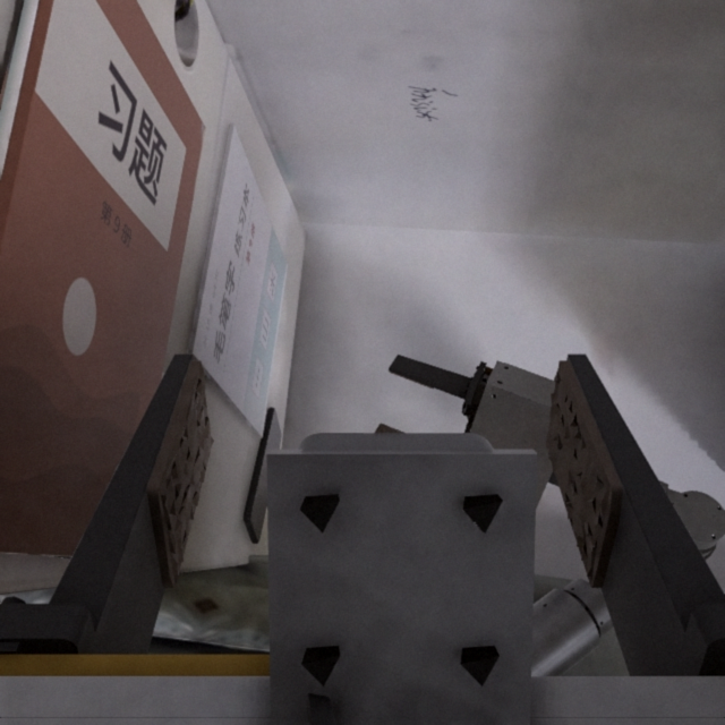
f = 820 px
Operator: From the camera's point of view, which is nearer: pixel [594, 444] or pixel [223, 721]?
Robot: pixel [223, 721]
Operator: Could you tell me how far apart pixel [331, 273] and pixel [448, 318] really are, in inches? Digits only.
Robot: 7
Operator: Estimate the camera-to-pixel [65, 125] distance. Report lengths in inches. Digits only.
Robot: 15
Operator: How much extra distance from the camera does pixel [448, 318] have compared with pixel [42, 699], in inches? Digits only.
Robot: 38
